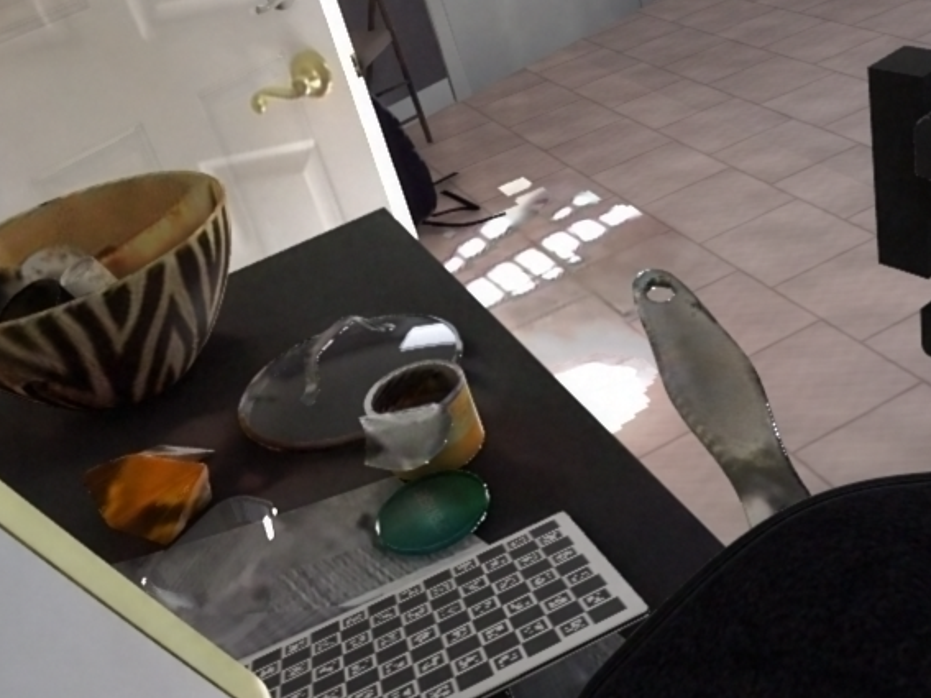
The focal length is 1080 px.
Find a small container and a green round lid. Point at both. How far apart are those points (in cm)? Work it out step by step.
Small container: at (442, 422), depth ≈ 81.4 cm
Green round lid: at (424, 523), depth ≈ 81.1 cm
Gap in the image plane ≈ 7.5 cm
Depth gap = 81.4 - 81.1 = 0.3 cm
Total distance = √(gap in the image plane² + depth gap²) = √(7.5² + 0.3²) = 7.5 cm
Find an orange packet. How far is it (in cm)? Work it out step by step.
Position in the image: (125, 495)
Edge pixels: (102, 514), (208, 479)
Size in pixels = √((208 - 102)² + (514 - 479)²) = 112 px
Real size ≈ 8.5 cm
Depth = focal length × real size / size in pixels = 1080 × 8.5 / 112 = 82.0 cm
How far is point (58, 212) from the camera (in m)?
1.16
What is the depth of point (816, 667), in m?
0.23
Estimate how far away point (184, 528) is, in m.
0.88
